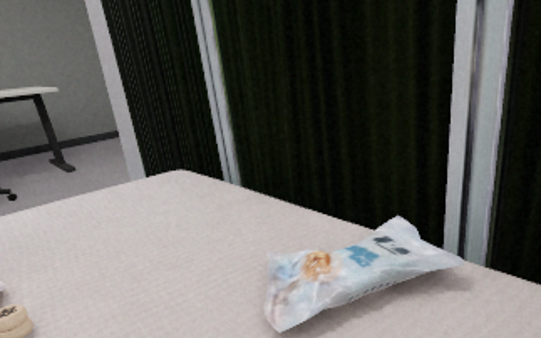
Camera-to-point at (x=454, y=260) range, in centimeters?
Answer: The point at (x=454, y=260) is at a depth of 30.3 cm.
How far is the point at (x=406, y=256) from where the picture was taken, in centimeters?
Answer: As far as I can tell, the point at (x=406, y=256) is 31.4 cm from the camera.
Can you tell me whether the point at (x=414, y=248) or the point at (x=293, y=318) is closer to the camera?
Answer: From the camera's viewpoint, the closer of the point at (x=414, y=248) and the point at (x=293, y=318) is the point at (x=293, y=318).
Need depth of the point at (x=280, y=270) from the camera. Report lengths in centimeters.
Answer: Seen from the camera, the point at (x=280, y=270) lies at a depth of 34.6 cm.
Say the depth of the point at (x=382, y=280). Report lengths in centimeters.
Answer: The point at (x=382, y=280) has a depth from the camera of 29.8 cm.
